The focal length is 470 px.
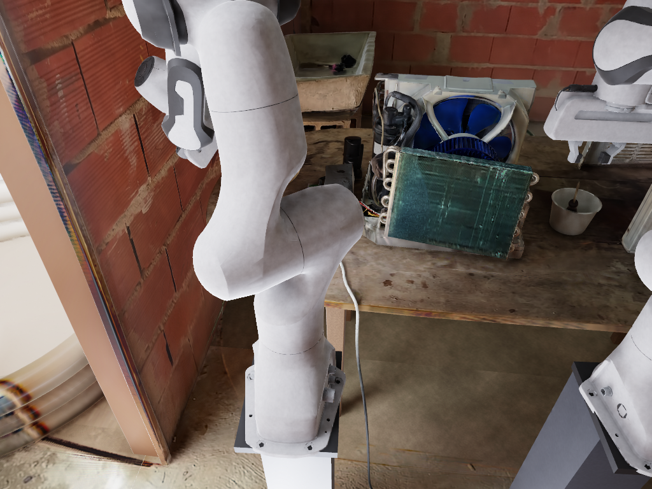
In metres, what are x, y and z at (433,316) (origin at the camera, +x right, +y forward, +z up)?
(0.234, 1.023, -0.157)

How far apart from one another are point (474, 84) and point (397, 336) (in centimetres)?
113.2

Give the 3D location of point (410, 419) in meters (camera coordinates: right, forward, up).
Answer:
(0.301, 1.679, -0.623)

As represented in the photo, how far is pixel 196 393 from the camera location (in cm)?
177.7

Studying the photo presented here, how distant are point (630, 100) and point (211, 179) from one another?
1400 mm

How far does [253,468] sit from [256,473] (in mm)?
20

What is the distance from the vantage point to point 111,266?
3.753ft

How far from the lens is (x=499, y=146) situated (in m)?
1.232

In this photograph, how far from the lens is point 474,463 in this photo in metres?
1.551

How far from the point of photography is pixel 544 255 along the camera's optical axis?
115.0 cm

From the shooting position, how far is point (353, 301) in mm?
1029

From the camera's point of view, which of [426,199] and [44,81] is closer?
[44,81]

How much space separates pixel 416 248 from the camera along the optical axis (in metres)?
1.168

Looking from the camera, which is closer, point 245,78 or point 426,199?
point 245,78

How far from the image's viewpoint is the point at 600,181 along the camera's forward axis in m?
1.402

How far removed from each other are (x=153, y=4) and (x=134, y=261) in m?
0.863

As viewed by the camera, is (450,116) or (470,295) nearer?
(470,295)
